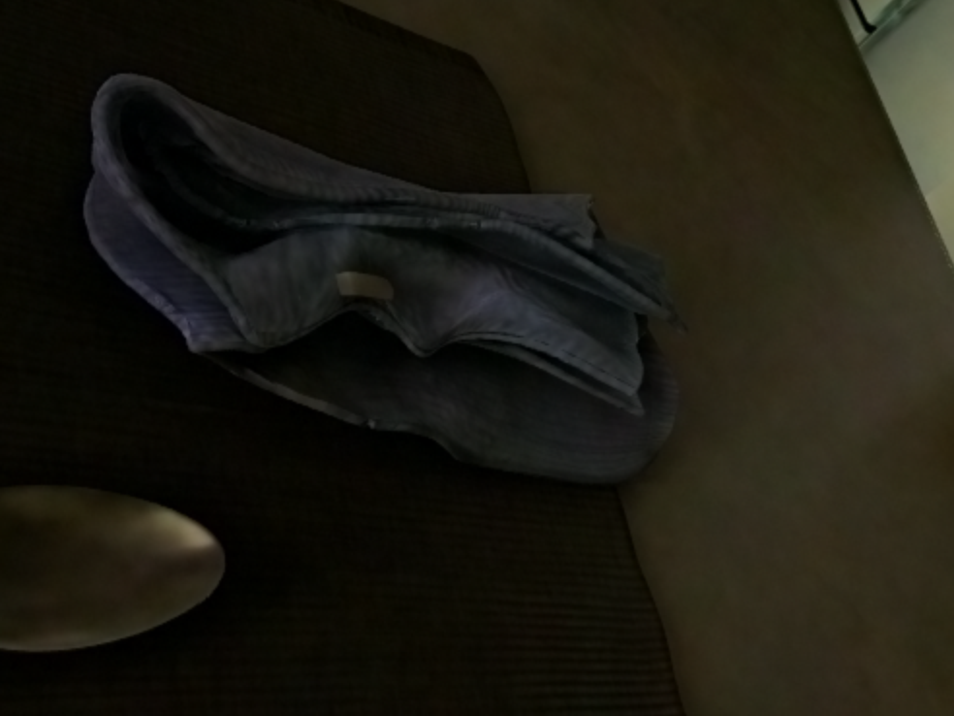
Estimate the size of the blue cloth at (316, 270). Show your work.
Actual span ≈ 16.2 cm
Edge pixels: (81, 206), (670, 368)
Apparent span = √((670 − 81)² + (368 − 206)²) = 611 px
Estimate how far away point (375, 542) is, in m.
0.251
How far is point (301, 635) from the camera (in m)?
0.226
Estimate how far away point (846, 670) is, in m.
0.339
